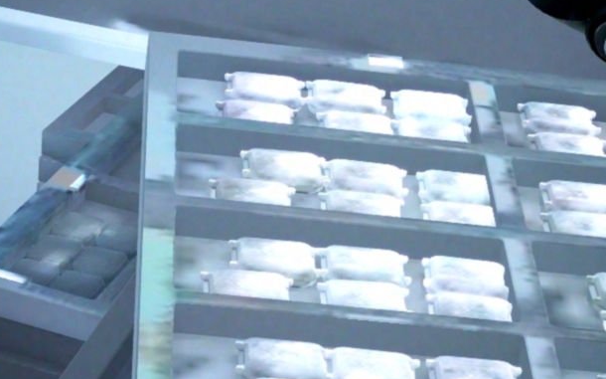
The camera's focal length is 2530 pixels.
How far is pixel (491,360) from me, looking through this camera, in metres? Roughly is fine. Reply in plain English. Around 1.3 metres.
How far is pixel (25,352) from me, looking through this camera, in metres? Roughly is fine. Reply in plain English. Around 2.0 metres.
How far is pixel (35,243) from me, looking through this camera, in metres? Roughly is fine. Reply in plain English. Around 2.1 metres.
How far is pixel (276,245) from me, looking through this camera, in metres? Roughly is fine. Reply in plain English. Around 1.4 metres.
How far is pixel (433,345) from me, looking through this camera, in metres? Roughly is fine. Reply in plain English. Around 1.3 metres.
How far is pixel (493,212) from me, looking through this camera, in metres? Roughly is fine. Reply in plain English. Around 1.4 metres.
